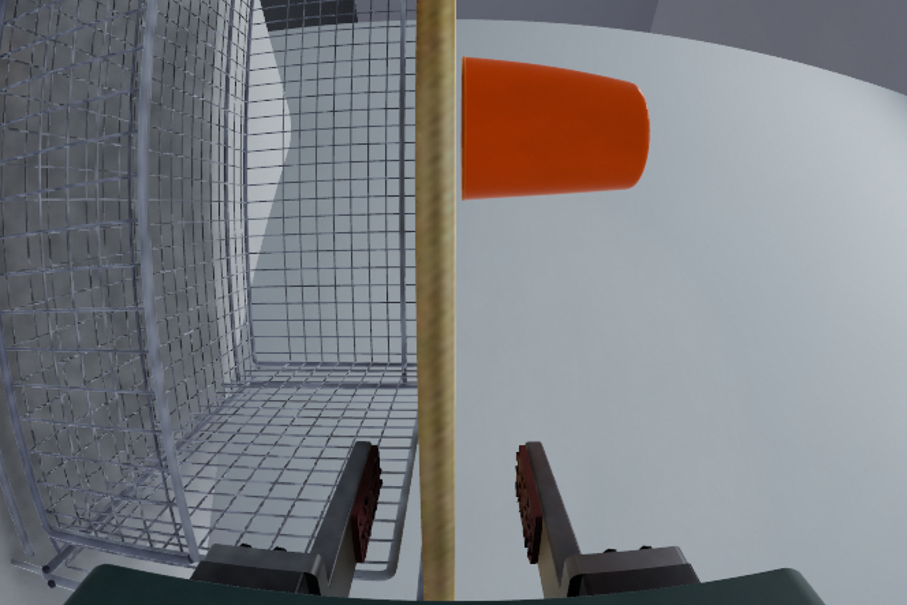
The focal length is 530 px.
### Would you need to slide right to line up with the orange cup? Return a boolean.
True

### Would you need to slide right to line up with the spot at (x=622, y=108)? Return a boolean.
True

### Would you need to slide right to line up with the spot at (x=611, y=79)? Return a boolean.
True

### Would you need to slide right to line up with the spot at (x=503, y=172)? Return a boolean.
True

### What's the approach-axis offset to the orange cup from the fingertips? Measure in millimetres.
Along the gripper's pointing direction, the orange cup lies ahead of the fingertips by 75 millimeters.

